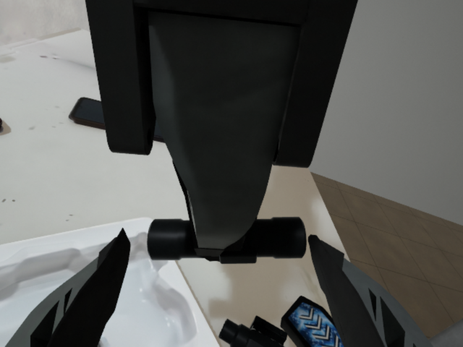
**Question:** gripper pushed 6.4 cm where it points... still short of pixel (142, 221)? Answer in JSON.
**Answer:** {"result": true}

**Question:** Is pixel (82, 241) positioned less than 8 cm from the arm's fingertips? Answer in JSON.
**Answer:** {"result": false}

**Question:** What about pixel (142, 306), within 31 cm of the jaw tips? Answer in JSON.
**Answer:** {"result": true}

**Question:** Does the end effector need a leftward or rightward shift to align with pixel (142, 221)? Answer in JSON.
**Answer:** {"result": "left"}

